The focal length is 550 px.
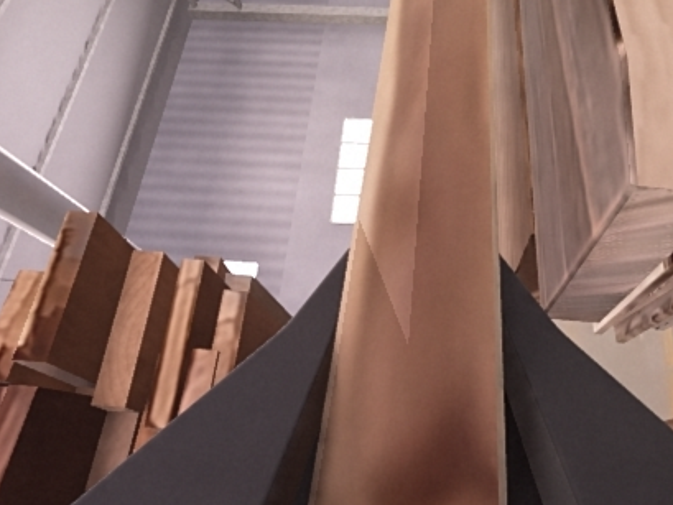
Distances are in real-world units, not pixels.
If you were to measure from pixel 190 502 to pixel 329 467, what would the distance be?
0.071 ft

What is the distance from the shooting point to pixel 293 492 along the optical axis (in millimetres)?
68

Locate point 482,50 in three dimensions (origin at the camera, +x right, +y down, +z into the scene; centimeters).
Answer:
(2.6, -3.6, 8.7)

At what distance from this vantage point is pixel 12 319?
1.183 feet

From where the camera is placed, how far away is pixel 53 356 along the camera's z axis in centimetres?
35.0

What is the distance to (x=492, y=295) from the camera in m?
0.066

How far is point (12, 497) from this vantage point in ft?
1.086

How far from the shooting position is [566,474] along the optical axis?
0.175ft

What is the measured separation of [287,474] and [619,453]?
34mm

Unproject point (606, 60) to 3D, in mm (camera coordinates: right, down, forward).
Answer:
(61, -44, 109)

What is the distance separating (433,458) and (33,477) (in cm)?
34.2

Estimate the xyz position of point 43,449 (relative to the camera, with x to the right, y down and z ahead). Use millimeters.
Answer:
(-156, 100, 350)

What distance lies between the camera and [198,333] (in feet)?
1.312

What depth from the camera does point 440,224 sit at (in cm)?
7.7

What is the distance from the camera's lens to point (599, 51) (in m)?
0.114
